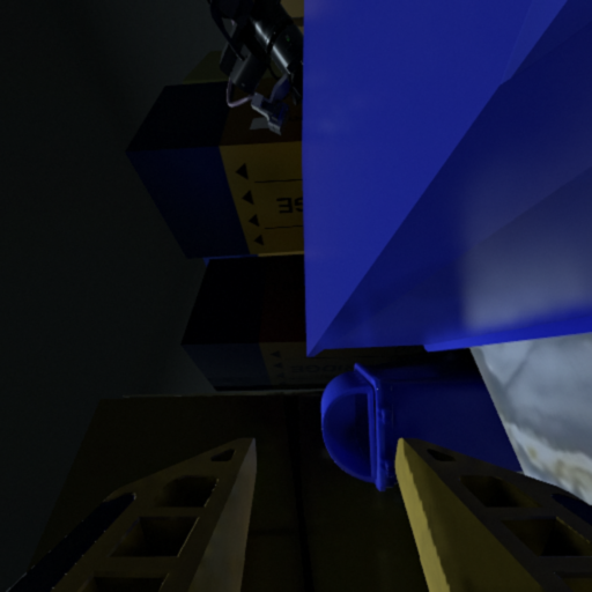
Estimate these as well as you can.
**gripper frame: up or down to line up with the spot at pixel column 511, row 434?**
Down.

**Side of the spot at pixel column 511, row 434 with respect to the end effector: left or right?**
Right.

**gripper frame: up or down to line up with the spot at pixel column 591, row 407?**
Down.

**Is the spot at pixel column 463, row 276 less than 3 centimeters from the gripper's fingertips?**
No.

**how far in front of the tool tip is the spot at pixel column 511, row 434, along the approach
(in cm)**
About 16.2 centimeters.

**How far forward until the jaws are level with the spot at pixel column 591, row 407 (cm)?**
About 10.4 centimeters.

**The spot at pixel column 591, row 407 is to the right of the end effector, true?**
Yes.

